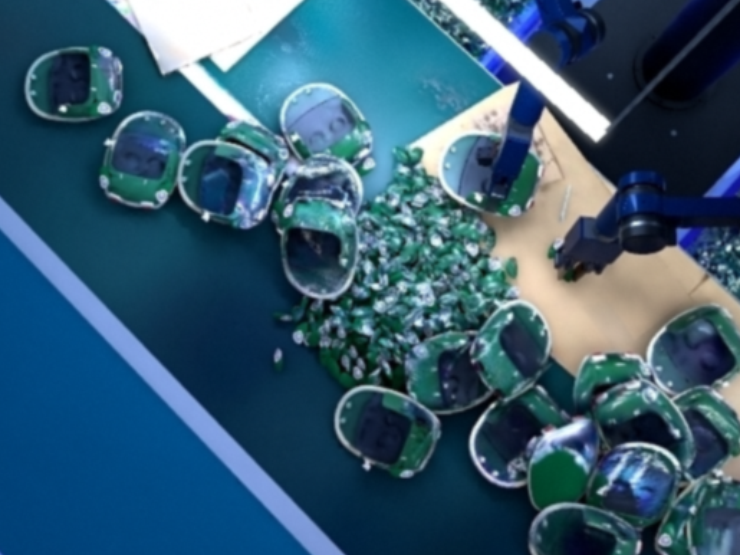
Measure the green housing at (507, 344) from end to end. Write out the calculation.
Physical size: about 13.1 cm
Endpoints: (485, 322), (540, 376)
Size in the image = sqrt((540 - 485)^2 + (376 - 322)^2) = 77 px
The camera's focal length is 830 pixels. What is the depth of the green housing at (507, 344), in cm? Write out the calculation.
Distance = focal length * physical size / size in the image = 830 * 13.1 / 77 = 141.2 cm
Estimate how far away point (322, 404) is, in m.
1.490
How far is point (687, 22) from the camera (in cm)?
165.8
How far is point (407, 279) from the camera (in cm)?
147.8
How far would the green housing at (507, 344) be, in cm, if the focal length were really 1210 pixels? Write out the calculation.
Distance = focal length * physical size / size in the image = 1210 * 13.1 / 77 = 205.9 cm
